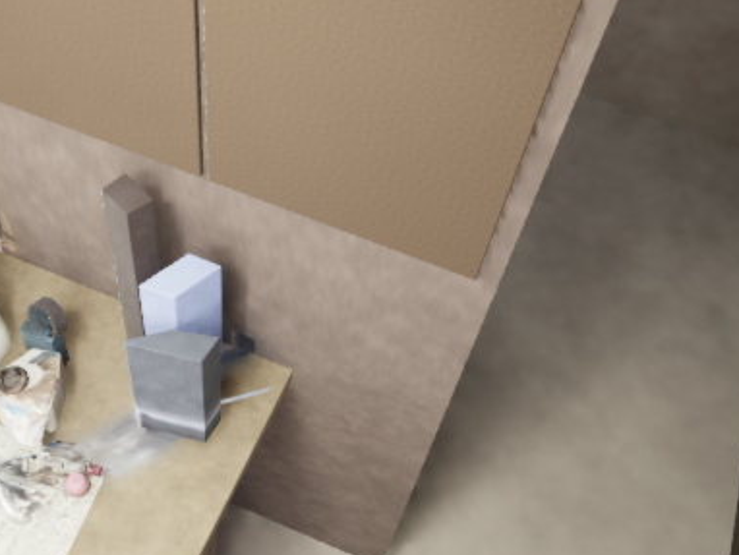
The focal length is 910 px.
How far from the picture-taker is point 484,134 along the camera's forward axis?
100.7 cm

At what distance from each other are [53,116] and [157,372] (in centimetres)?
39.0

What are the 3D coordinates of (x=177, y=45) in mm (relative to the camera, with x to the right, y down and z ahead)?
(-228, -275, 1072)

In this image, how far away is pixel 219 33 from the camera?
103.4 cm

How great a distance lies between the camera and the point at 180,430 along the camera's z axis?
4.749ft

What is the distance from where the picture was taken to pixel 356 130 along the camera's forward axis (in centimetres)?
107.2

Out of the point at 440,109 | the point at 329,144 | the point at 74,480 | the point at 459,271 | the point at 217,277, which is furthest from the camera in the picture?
the point at 74,480

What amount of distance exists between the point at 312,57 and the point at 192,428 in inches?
26.72

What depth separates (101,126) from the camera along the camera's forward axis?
4.064 ft

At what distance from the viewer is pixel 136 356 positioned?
50.55 inches

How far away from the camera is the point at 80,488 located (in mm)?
1375

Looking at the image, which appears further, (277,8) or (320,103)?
(320,103)

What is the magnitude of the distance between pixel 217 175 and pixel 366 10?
37.7cm

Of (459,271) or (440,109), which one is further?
(459,271)

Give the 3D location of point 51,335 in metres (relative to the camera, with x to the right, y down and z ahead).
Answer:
(-0.507, 0.092, 1.428)

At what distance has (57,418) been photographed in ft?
4.709

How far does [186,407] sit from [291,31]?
634 millimetres
